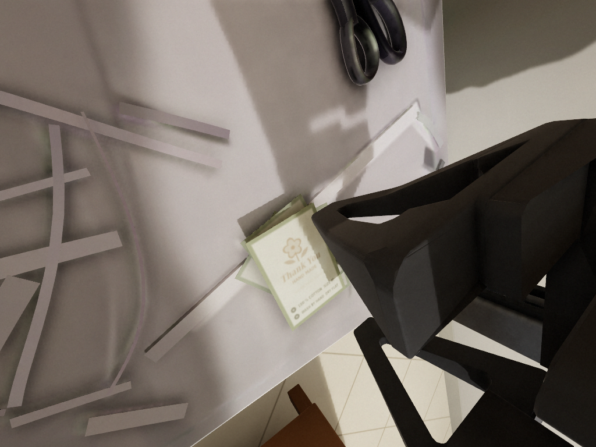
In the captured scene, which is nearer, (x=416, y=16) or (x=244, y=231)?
(x=244, y=231)

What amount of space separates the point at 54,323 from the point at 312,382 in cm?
127.5

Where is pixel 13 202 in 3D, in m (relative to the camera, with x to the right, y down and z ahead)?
(-0.104, -0.008, 0.092)

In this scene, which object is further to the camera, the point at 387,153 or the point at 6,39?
the point at 387,153

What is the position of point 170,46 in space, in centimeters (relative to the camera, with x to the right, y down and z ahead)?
(-5.4, -7.5, 10.6)

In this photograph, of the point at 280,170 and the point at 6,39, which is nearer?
the point at 6,39

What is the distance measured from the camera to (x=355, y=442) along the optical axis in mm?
1412

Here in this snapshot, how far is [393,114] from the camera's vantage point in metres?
0.176

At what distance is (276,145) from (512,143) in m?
0.102

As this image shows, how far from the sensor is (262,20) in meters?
0.122

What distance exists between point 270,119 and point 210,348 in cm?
13.0

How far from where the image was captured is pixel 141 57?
102mm

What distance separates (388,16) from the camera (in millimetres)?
149

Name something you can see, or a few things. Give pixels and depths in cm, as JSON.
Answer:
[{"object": "black scissors", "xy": [358, 25], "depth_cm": 13.8}, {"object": "long white paper strip", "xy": [173, 339], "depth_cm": 12.8}]

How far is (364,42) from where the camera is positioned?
14.5 centimetres

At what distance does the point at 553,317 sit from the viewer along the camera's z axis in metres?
0.068

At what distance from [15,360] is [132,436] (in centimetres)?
6.7

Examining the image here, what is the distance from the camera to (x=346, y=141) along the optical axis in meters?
0.160
